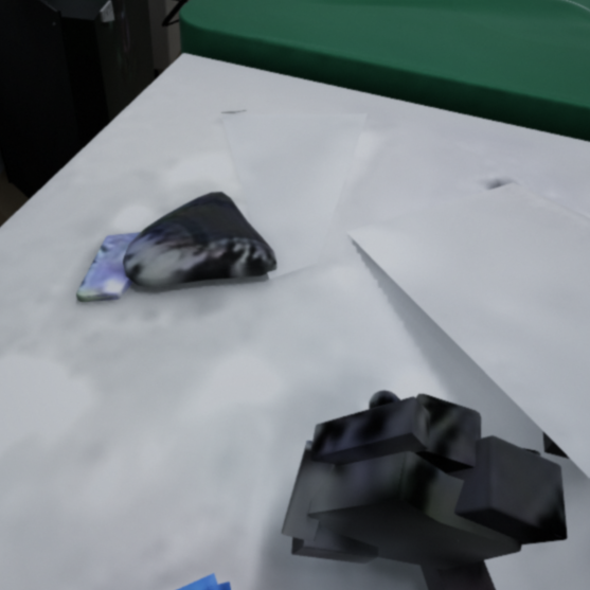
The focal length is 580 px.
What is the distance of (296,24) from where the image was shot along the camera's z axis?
2.395ft

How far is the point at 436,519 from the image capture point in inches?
9.47

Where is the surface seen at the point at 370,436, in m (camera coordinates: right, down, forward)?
(0.033, 0.062, 0.252)

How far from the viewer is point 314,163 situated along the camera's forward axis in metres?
0.559

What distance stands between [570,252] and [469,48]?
377 mm

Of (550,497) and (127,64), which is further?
(127,64)

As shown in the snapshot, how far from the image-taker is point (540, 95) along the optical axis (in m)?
0.654

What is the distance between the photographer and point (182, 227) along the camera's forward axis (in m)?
0.448

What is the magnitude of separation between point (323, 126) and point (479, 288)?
0.271 meters

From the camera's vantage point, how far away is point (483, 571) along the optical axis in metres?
0.281

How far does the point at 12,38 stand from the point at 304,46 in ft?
2.692

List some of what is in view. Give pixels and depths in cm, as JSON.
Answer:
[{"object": "white paper sheet", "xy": [562, 359], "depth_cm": 37.1}]

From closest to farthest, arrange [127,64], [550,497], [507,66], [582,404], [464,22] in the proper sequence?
[550,497]
[582,404]
[507,66]
[464,22]
[127,64]

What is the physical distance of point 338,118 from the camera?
625 millimetres

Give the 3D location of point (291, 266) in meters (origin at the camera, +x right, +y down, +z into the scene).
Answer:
(-0.003, -0.022, 0.452)

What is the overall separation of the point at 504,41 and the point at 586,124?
0.173 meters

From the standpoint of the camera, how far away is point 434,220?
20.06 inches

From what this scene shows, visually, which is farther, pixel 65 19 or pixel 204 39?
pixel 65 19
